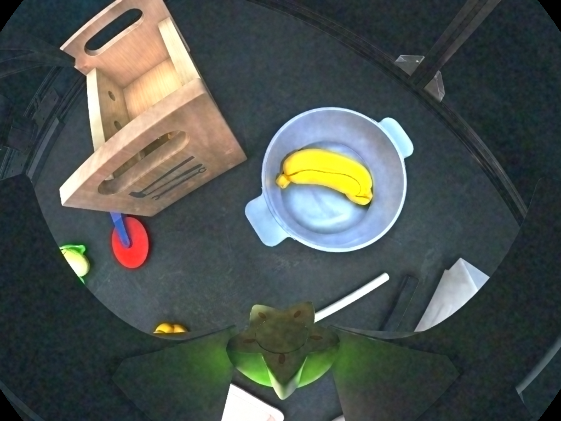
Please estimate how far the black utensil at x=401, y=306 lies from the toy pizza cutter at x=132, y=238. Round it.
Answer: The distance is about 30 cm.
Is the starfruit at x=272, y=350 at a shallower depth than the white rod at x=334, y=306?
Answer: yes
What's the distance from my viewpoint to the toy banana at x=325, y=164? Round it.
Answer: The camera is 19 cm from the toy banana at x=325, y=164.
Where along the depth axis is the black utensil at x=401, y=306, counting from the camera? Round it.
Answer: 20 cm from the camera.
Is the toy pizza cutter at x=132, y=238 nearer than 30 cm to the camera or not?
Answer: yes
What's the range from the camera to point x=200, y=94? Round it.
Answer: 11 cm, roughly.
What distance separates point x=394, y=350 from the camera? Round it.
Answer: Roughly 4 cm from the viewpoint.
